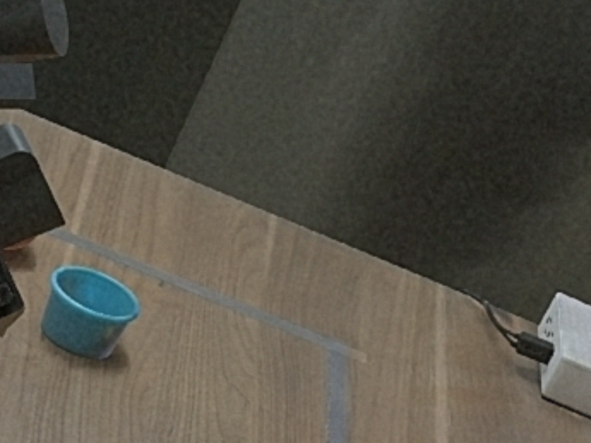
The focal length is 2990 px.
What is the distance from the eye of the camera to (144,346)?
2.415m

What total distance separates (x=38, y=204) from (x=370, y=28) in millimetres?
2102

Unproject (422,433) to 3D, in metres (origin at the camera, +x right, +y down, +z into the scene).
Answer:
(0.105, 0.177, 2.486)

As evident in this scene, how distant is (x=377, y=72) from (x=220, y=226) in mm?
1290

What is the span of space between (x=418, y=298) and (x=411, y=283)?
0.092ft

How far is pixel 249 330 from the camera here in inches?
99.19

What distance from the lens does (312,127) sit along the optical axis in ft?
13.044

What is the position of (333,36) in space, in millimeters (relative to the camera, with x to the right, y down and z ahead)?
(50, -242, 3922)

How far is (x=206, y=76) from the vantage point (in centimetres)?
394.9

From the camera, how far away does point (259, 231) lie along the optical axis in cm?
270.6

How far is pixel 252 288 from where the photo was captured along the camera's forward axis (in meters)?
2.596

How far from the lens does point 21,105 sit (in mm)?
2057

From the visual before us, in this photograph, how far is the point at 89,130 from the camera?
3.960 metres

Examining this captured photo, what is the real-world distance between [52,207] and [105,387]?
499mm
